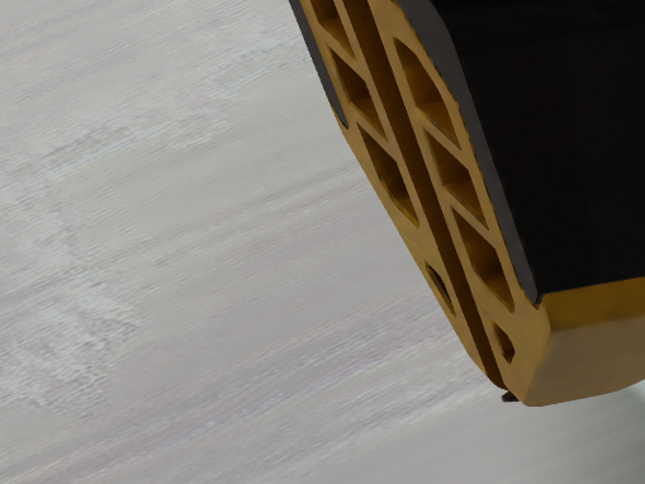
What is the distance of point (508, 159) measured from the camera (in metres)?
0.317

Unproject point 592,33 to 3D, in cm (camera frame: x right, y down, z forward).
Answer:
(2.6, -2.0, 31.3)

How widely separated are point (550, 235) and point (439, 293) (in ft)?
0.153

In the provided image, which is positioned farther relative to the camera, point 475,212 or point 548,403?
point 548,403

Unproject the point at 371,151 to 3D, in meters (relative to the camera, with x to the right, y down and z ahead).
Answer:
(0.006, -0.010, 0.366)

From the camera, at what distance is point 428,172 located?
1.133 ft

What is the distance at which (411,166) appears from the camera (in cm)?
35.1

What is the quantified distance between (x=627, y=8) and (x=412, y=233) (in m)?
0.059

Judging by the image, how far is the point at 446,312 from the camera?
0.370m

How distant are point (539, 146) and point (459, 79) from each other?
0.037 ft

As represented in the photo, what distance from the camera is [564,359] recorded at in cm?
34.3

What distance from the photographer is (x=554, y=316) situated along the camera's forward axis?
329mm

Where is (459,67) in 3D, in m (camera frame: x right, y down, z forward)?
(0.013, -0.017, 0.311)

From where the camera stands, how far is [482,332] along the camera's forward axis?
364 mm

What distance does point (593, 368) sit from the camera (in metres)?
0.352

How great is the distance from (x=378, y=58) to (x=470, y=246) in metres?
0.023

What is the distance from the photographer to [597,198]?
324 millimetres
